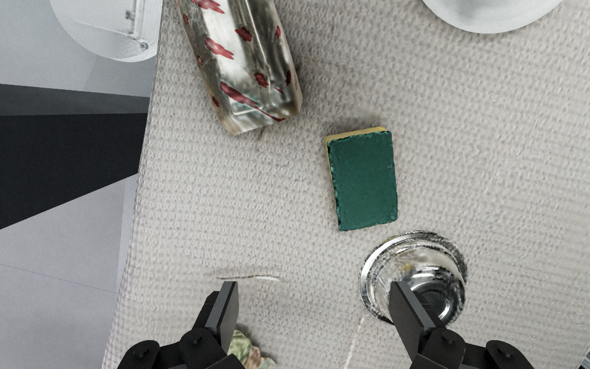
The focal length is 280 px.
Query: Does the shiny wrapped package at x=265, y=90 appear closer to the camera than the surface at x=486, y=101 in this picture? True or false?
Result: True
Query: How far from the camera would you say the surface at x=439, y=83 is in millimeters? Digits only.
Result: 283
Query: In this image, is the surface at x=237, y=90 over 400 millimeters away from the camera? True or false?
Result: False
Query: Find out if the surface at x=534, y=173 is farther than 200 millimeters from the camera
True or false?
Result: True
